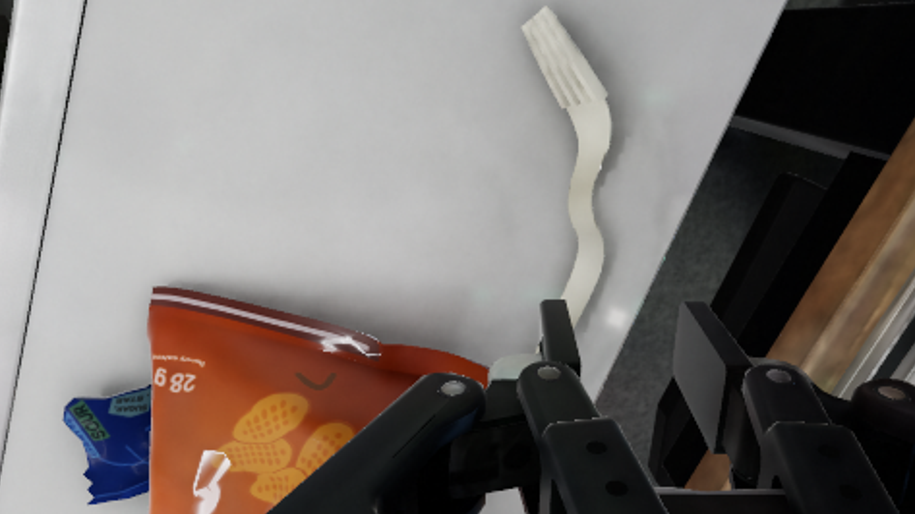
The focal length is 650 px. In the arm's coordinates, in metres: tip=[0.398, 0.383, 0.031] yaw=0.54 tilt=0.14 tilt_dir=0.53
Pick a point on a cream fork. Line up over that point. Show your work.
Cream fork: at (560, 74)
Spot straight below the gripper: (561, 253)
Offset right in the image: about -0.006 m
Offset up in the image: about 0.063 m
Image right, in the arm's axes = (cos(yaw), sin(yaw)) = (cos(0.54), sin(0.54)) = (0.858, 0.514)
Image up, in the arm's axes = (-sin(yaw), cos(yaw)) = (-0.514, 0.858)
Move = offset right * image right + offset up * image up = -0.006 * (0.858, 0.514) + 0.063 * (-0.514, 0.858) = (-0.038, 0.051) m
New position = tip + move = (0.398, 0.383) + (-0.038, 0.051) = (0.360, 0.434) m
Length of the move = sqrt((-0.038)^2 + 0.051^2) = 0.064 m
Lined up already (within 0.02 m)? 0.064 >= 0.02, so no
